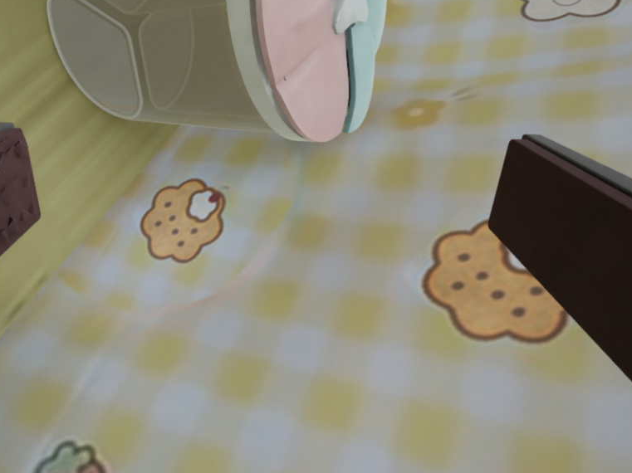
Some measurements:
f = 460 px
The gripper's remaining advance to be level with the spot at column 48, row 163 is 0.170 m.
The gripper's remaining advance to be level with the spot at column 19, row 47 is 0.174 m.
In the wrist camera view, aligning the jaws with the spot at column 19, row 47 takes a move of 0.134 m left and 0.009 m up.
